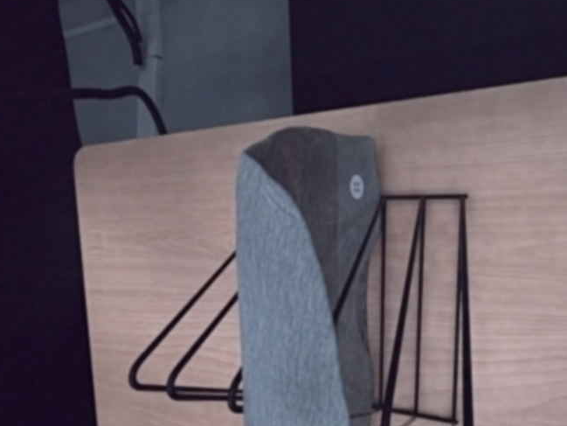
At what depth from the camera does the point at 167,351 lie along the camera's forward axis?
0.390 metres

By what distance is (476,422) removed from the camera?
242 millimetres

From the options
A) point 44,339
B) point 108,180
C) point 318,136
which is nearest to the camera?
point 318,136

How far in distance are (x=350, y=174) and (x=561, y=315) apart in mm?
190

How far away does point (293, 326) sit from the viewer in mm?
108

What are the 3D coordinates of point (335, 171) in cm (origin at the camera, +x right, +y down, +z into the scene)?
(3.9, -2.8, 23.9)

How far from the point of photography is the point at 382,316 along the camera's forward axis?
27.6 centimetres

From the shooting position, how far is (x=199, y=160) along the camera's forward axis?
370mm

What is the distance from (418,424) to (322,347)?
24.2 cm

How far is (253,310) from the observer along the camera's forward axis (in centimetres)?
12.8

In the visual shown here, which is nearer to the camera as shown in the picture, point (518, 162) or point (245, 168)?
point (245, 168)

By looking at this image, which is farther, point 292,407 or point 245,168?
point 245,168

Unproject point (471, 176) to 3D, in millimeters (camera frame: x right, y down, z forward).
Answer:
(148, -28, 252)

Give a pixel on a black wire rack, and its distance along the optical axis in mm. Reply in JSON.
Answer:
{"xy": [387, 411], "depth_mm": 109}

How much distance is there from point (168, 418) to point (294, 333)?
373mm

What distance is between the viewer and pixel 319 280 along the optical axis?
0.103 meters

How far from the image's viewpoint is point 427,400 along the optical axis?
0.260 m

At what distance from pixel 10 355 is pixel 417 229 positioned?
154.9cm
